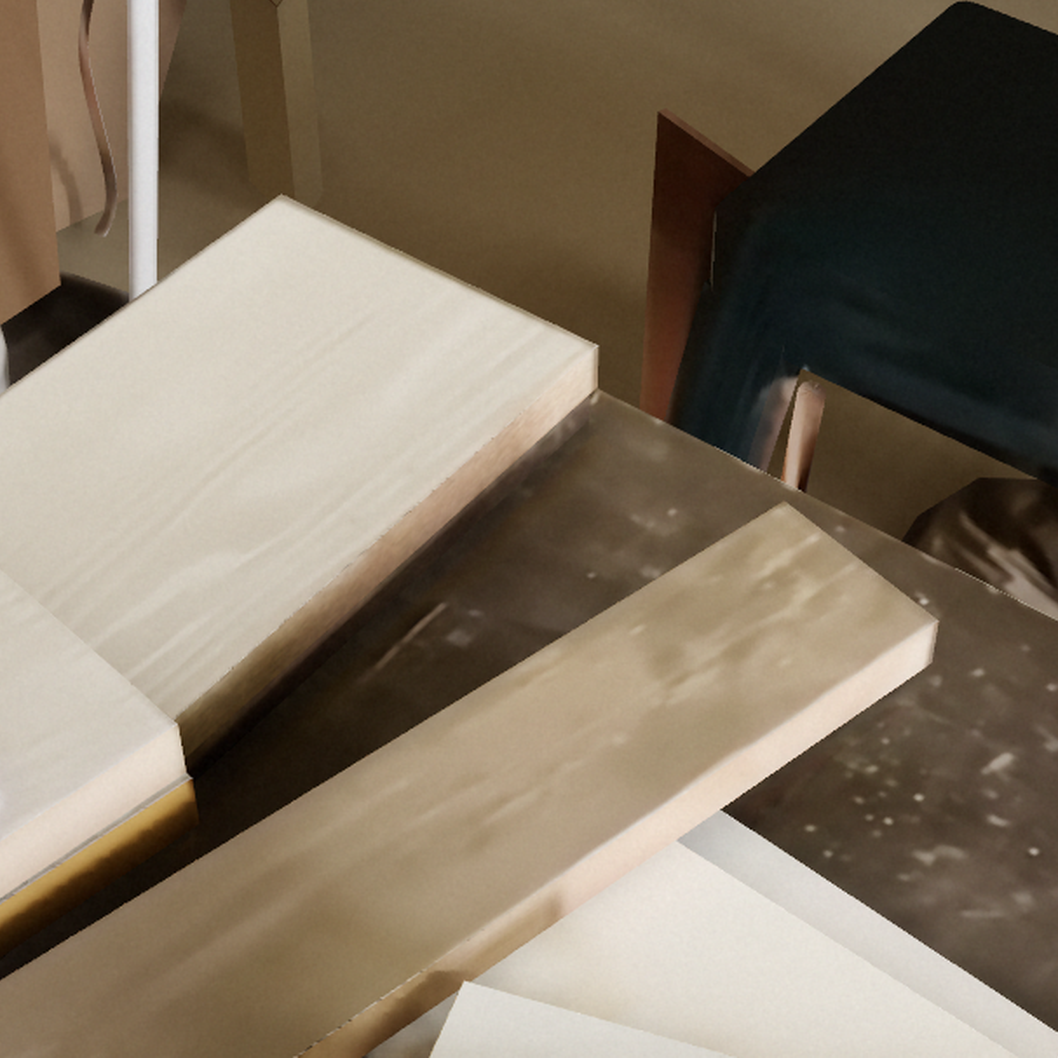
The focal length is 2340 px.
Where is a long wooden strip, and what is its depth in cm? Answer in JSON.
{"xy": [349, 966], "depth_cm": 52.8}
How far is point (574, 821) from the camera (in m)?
0.561
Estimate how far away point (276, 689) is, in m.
0.647
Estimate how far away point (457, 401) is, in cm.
69.5
